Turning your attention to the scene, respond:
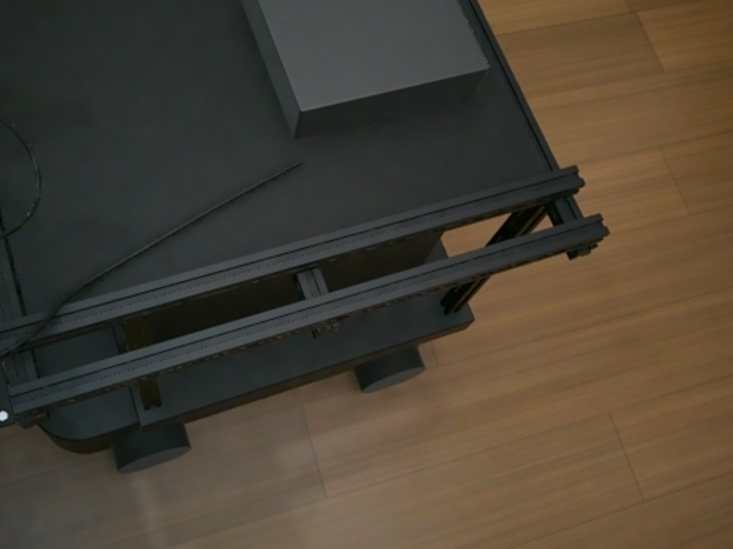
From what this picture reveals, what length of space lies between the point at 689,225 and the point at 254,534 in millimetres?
1246

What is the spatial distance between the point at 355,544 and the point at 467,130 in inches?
35.59

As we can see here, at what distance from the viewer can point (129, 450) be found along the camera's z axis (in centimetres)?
151.4

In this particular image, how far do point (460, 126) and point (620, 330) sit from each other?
97.0 centimetres

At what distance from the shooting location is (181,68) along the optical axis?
107.4 centimetres

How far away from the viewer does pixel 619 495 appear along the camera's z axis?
5.847 ft

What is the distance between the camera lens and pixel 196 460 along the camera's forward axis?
1.65 meters

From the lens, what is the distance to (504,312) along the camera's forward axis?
1.88m

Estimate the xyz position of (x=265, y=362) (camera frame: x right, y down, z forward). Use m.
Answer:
(-0.179, 0.155, 1.494)

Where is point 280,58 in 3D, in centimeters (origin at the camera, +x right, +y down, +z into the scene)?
(-10.5, -26.5, 102.5)

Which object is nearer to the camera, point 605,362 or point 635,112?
point 605,362

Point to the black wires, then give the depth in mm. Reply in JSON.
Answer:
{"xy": [256, 185], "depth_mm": 1027}

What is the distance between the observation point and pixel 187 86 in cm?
106.6

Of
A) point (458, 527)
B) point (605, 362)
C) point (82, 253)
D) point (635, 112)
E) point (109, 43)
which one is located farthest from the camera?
point (635, 112)

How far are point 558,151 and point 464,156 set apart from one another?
3.356ft

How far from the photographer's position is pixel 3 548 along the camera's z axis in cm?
153.3

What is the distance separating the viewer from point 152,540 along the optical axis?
1585mm

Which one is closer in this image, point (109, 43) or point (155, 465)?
point (109, 43)
